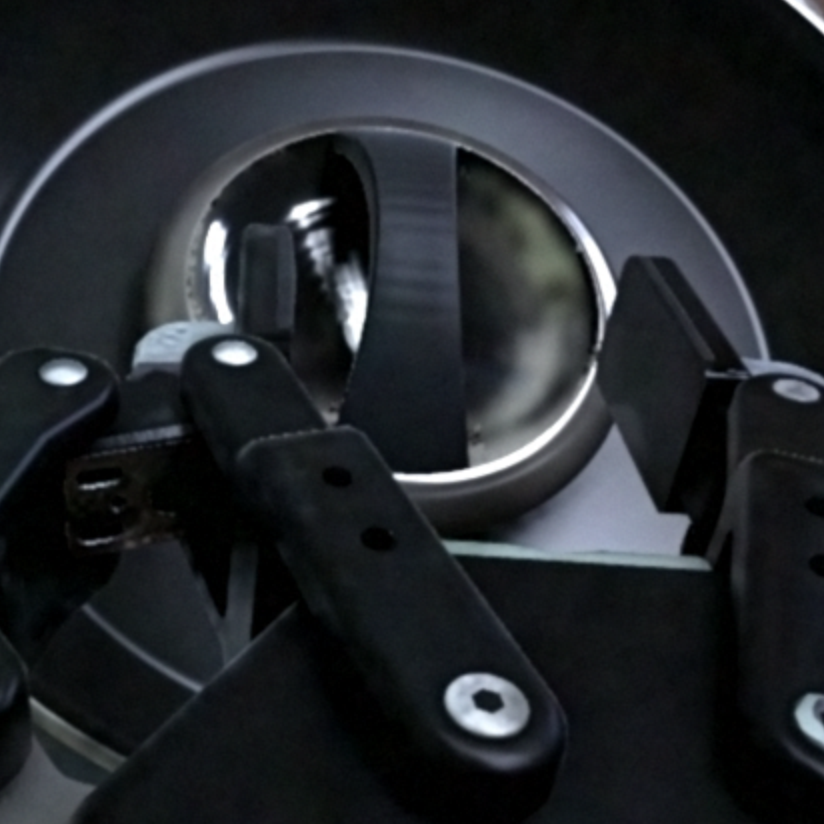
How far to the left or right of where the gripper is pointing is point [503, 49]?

Right by 2.7 cm.

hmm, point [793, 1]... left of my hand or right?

Right.

